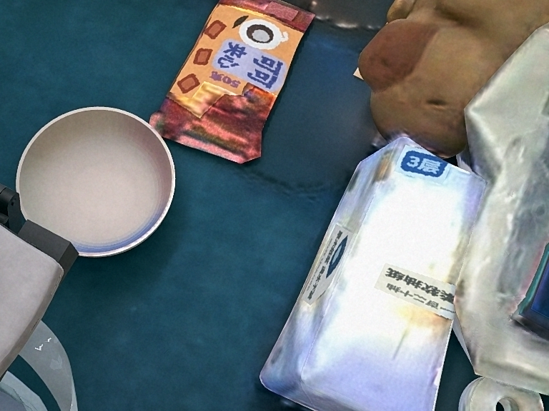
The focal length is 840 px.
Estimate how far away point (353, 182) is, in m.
0.712
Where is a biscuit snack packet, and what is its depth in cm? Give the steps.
Pixel: (244, 78)
Endpoints: (188, 55), (280, 91)
Apparent span = sqrt((280 - 188)^2 + (91 - 55)^2) = 99 px
Actual span ≈ 8.7 cm
Distance = focal length * actual span / apparent span = 840 * 8.7 / 99 = 73.8 cm
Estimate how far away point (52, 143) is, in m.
0.687
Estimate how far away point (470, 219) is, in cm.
65.6
